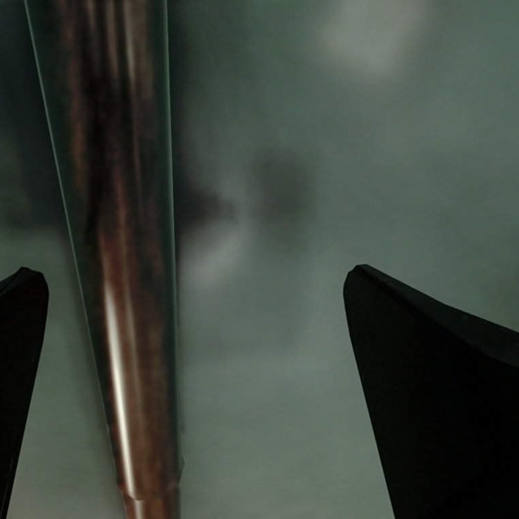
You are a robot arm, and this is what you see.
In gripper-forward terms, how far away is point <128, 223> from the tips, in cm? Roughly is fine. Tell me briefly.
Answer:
Around 1 centimetre forward.
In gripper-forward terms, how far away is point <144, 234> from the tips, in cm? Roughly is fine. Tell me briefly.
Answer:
Around 1 centimetre forward.
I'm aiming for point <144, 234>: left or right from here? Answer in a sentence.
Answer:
For point <144, 234>, it's left.
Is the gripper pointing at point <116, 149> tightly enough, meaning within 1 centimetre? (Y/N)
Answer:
N.
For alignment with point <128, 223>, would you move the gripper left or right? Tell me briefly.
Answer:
Left!
